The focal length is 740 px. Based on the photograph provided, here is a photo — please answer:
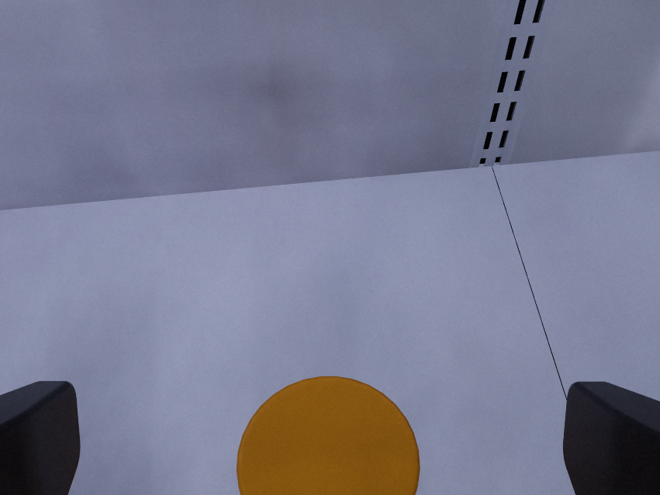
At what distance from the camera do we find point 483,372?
0.422 m

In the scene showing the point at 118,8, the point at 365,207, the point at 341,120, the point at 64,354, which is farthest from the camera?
the point at 365,207

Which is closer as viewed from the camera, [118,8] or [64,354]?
[118,8]

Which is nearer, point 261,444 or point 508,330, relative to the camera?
point 261,444

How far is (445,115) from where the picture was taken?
0.465 m

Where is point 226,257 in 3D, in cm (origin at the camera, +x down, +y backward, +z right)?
(0.7, -46.7, -6.5)

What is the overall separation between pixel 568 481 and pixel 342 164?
0.773 ft

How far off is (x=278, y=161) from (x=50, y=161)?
0.469ft

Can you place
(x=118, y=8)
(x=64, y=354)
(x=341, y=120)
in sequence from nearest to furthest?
1. (x=118, y=8)
2. (x=64, y=354)
3. (x=341, y=120)

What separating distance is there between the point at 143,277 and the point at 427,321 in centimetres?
17.7

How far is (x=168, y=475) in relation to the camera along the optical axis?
38.8cm

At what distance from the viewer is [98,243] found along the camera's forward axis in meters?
0.474

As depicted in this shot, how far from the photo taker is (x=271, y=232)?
0.479 metres

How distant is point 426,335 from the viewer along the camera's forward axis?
435 mm

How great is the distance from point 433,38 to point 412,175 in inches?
4.53

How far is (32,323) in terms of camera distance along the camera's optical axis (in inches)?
17.32

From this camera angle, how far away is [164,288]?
45.4 centimetres

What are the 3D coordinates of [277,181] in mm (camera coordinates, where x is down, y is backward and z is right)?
(-45, -498, -36)

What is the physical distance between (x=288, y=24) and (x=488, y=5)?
10.9cm

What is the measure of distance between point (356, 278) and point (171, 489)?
16.3cm

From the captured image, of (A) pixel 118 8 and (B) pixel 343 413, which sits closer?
(B) pixel 343 413

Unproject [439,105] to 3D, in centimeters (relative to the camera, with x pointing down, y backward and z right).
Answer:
(-8.8, -45.7, 6.8)

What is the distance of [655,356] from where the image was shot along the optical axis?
428 mm
